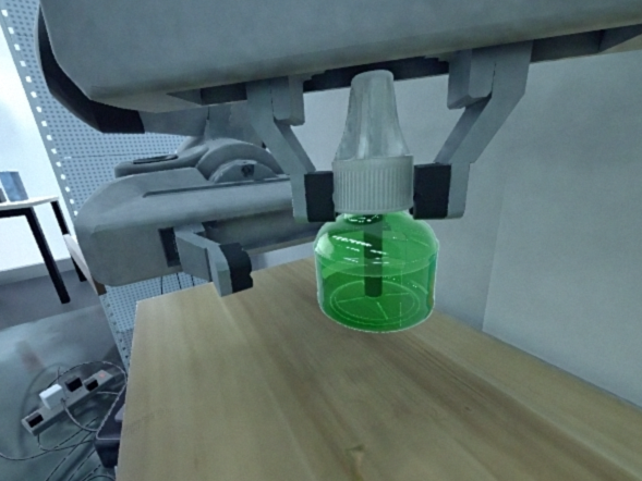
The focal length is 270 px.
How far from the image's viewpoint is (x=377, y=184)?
0.271 ft

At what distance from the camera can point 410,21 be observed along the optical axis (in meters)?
0.066

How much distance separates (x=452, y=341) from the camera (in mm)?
253

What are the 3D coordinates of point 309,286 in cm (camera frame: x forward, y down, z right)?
(37.6, 6.6, -1.8)

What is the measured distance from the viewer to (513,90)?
73 millimetres

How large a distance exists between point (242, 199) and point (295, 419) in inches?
6.09

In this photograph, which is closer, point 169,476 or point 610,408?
point 169,476

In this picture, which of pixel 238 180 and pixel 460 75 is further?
pixel 238 180

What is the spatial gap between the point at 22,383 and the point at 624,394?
188.5cm

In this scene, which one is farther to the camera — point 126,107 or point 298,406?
point 298,406

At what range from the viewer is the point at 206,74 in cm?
7.7

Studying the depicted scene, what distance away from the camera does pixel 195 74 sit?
0.254 feet

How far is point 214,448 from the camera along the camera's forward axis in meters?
0.165

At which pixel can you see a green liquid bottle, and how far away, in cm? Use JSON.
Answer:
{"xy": [370, 291], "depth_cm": 8.4}

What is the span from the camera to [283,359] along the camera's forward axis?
23.9 centimetres

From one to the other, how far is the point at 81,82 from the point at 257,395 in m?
0.212

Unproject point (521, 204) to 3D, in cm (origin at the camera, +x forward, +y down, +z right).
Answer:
(21.9, -2.9, 15.8)

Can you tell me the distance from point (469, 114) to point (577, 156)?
0.162 m
